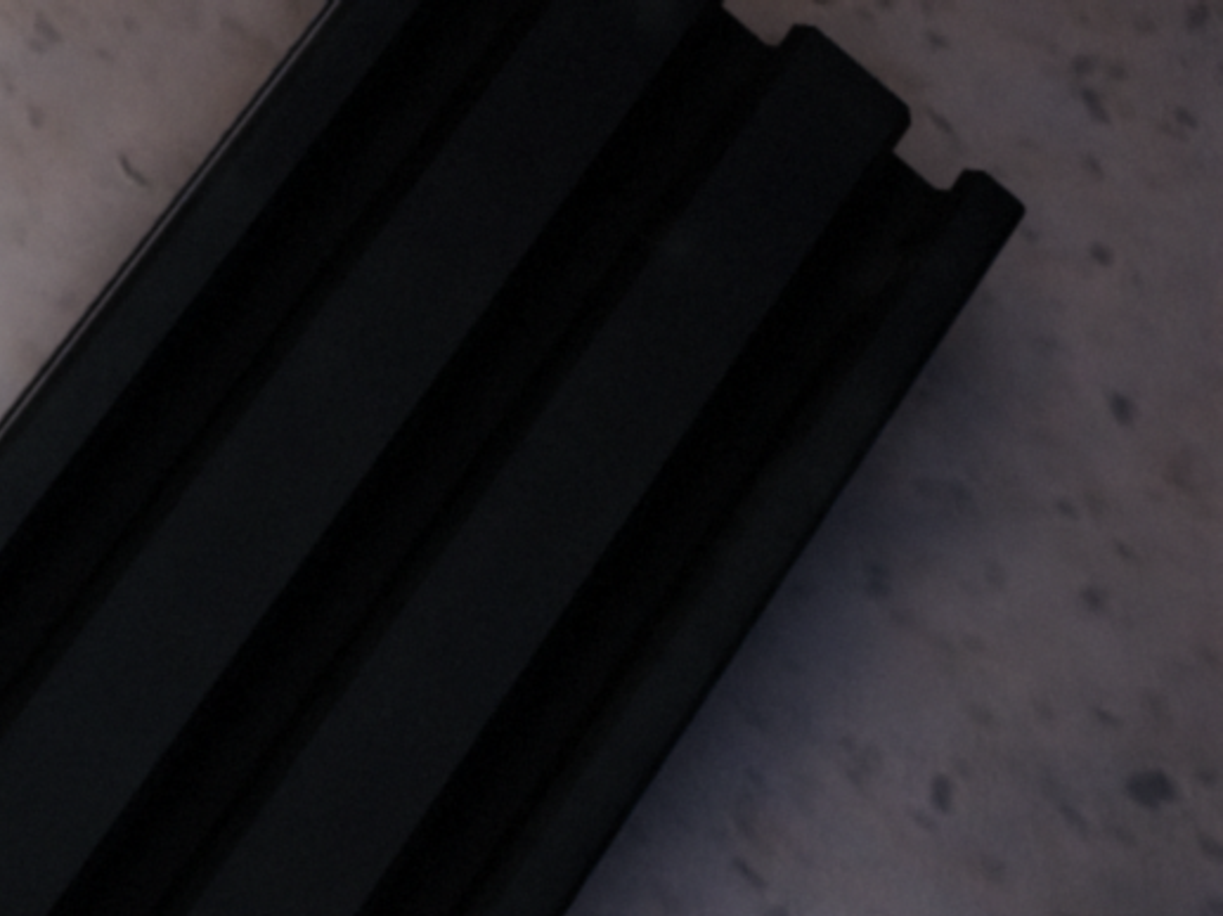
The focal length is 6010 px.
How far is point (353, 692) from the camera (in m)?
0.485
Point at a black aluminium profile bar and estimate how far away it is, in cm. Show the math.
Location: (8, 803)
Edge pixels: (4, 414), (591, 873)
Span in pixels = √((591 − 4)² + (873 − 414)²) = 745 px
Physical span ≈ 6.0 cm
Depth = focal length × physical span ÷ span in pixels = 6010 × 6.0 ÷ 745 = 48.4 cm
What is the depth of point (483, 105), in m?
0.513
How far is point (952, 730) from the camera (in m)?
0.536
